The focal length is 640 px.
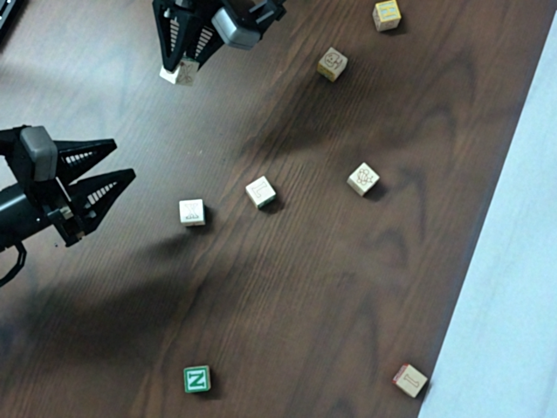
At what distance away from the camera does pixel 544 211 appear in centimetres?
68.2

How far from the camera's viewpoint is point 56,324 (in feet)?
2.817

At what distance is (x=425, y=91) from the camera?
0.935 meters

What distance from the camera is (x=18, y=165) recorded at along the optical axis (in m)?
0.619

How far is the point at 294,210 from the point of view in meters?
0.896

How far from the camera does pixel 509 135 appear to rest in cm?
92.5

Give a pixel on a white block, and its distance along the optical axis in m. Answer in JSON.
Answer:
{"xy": [189, 67], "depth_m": 0.754}

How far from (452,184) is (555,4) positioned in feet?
1.074

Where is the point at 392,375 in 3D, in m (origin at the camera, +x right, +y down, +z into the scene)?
(0.152, 0.222, 0.856)

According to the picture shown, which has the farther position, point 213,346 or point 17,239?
point 213,346

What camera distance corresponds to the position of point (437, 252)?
88.9cm

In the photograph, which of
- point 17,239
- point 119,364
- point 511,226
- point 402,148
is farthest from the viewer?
point 402,148

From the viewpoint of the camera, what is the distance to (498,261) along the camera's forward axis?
0.769 meters

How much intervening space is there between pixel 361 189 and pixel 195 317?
28.6 cm

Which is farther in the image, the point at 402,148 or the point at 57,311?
the point at 402,148

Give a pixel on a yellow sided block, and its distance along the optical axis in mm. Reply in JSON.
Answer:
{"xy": [391, 13], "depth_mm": 926}

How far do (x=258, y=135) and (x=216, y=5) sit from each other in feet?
0.797

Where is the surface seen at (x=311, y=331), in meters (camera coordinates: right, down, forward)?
(0.044, 0.165, 0.864)

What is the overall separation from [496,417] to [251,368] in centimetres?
35.3
